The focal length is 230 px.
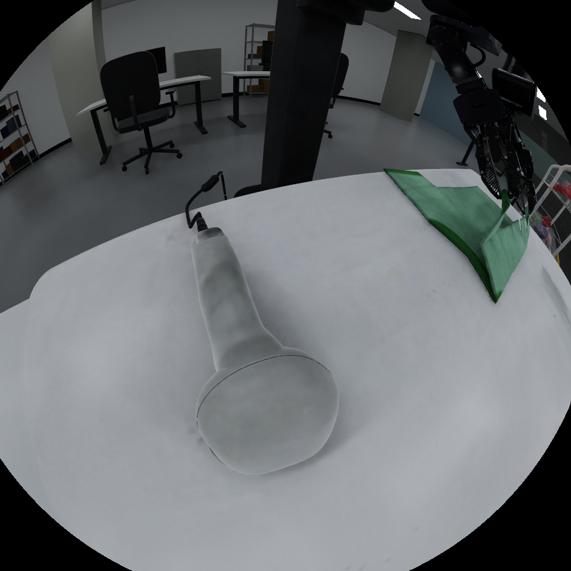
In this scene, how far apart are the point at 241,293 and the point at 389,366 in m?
0.133

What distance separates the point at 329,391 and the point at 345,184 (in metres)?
0.298

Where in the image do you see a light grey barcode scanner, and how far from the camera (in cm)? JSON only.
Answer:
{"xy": [288, 411], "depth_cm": 6.7}

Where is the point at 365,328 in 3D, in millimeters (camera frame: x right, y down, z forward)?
(67, 36, 178)

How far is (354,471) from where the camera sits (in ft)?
0.376

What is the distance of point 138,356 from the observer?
14.0 cm

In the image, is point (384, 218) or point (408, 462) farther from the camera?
point (384, 218)

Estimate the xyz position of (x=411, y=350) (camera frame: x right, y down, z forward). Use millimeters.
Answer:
(110, 58, 170)

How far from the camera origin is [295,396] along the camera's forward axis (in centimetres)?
6.7

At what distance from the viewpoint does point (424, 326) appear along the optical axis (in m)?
0.185

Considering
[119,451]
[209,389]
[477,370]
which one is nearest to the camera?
[209,389]

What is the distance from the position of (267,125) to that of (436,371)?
82.0cm

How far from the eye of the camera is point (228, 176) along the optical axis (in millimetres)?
1591

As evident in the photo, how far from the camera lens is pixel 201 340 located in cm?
15.6

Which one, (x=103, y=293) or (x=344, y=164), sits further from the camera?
(x=344, y=164)

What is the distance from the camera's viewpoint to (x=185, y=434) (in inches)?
4.62

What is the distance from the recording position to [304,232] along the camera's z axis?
0.758 ft

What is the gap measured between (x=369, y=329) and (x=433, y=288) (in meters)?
0.104
